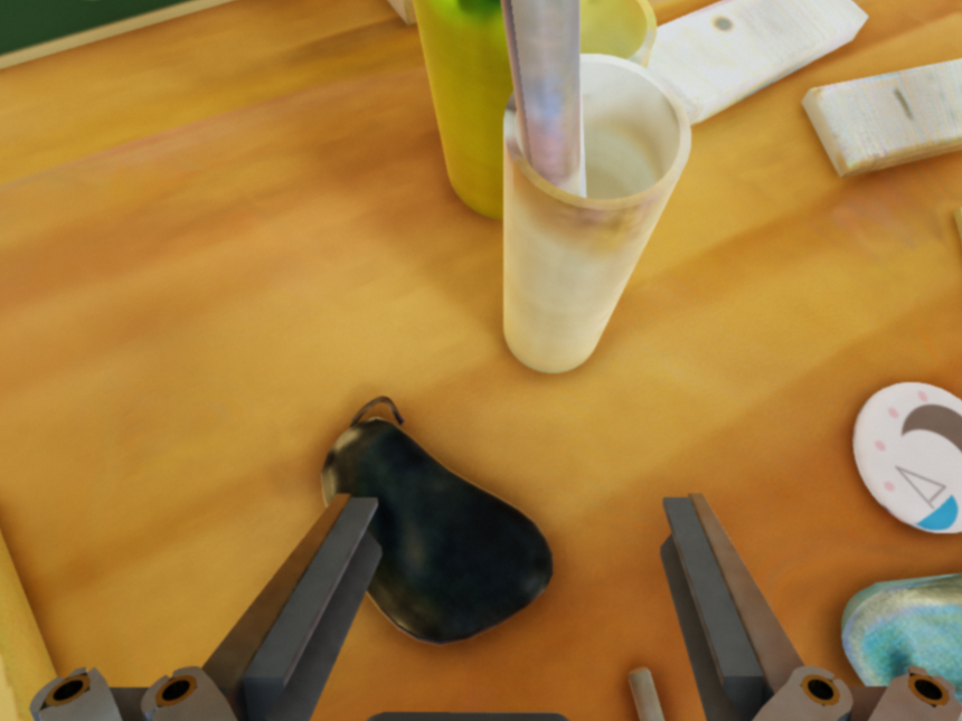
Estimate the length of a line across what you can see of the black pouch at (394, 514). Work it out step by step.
Physical span ≈ 8.1 cm
Edge pixels: (326, 457), (514, 615)
Span in pixels = √((514 - 326)² + (615 - 457)²) = 246 px
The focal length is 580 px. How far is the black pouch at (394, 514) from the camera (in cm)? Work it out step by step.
Depth = focal length · physical span / span in pixels = 580 · 8.1 / 246 = 19.1 cm
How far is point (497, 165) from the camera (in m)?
0.21
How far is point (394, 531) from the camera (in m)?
0.19
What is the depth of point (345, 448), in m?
0.20
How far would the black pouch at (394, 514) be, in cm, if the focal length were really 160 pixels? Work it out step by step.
Depth = focal length · physical span / span in pixels = 160 · 8.1 / 246 = 5.3 cm
